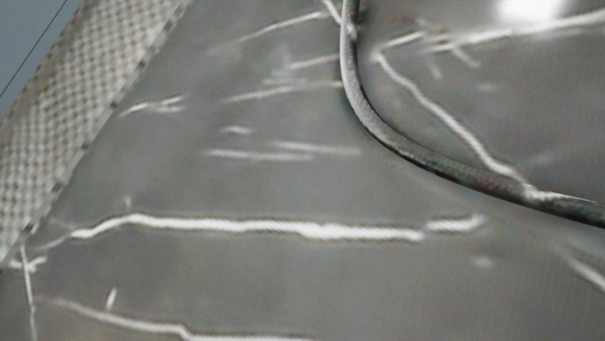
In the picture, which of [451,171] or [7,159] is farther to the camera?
[7,159]

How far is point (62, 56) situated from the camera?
22.6cm

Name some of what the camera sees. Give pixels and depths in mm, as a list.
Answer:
- dark cable (553, 207): 120 mm

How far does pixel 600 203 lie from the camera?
0.118 m

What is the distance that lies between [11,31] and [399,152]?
0.634ft

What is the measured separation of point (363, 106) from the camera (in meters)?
0.150

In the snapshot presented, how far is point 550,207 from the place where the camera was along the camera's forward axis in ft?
0.394

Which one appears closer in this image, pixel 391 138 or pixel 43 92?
pixel 391 138

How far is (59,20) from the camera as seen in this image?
231mm

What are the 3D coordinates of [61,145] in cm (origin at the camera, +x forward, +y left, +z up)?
(20.4, 10.8, 1.1)

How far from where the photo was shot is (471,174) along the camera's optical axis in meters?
0.130

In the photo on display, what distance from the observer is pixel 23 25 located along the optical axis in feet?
0.717

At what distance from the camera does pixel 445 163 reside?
0.134 metres

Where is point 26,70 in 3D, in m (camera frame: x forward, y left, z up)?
(0.228, 0.138, 0.050)

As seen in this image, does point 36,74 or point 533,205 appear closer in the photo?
point 533,205

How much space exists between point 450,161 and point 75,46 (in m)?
0.189

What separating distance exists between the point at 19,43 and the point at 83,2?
0.123ft

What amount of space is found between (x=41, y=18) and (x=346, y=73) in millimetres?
163
